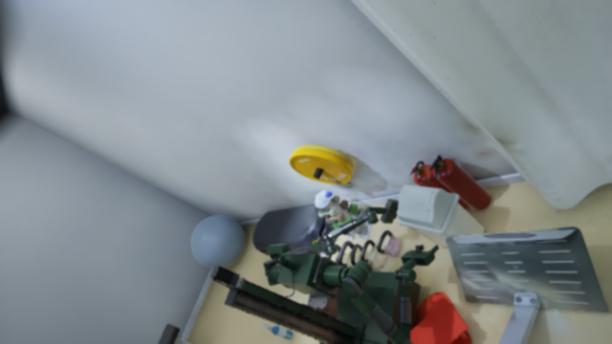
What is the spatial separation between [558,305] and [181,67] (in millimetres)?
2208

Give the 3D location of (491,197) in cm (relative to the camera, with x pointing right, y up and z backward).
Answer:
(107.0, -14.7, -210.5)

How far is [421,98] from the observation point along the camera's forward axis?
1.713m

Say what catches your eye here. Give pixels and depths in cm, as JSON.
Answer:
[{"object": "red fire extinguisher", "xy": [480, 198], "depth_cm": 205.5}, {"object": "yellow bumper plate", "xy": [311, 160], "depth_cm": 233.4}, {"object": "gray slotted platform", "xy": [551, 268], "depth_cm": 155.9}]

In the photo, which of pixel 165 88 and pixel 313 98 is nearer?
pixel 313 98

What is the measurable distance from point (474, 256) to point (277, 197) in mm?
1941

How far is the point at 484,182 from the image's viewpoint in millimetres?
2128

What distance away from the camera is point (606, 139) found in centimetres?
145.7

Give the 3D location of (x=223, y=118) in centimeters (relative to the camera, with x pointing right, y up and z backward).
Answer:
(-55.3, 35.5, -243.5)

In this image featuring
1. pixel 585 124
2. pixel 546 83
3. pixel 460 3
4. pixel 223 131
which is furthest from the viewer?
pixel 223 131

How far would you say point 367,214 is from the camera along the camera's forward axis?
2229 millimetres

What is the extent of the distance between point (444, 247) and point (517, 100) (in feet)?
3.521

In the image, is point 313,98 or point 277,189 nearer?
point 313,98

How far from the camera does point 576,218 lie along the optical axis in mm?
1716

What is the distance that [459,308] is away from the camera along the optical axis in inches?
75.89

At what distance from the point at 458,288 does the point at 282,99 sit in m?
1.421

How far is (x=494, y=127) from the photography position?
1.471 metres

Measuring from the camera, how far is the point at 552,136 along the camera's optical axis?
59.75 inches
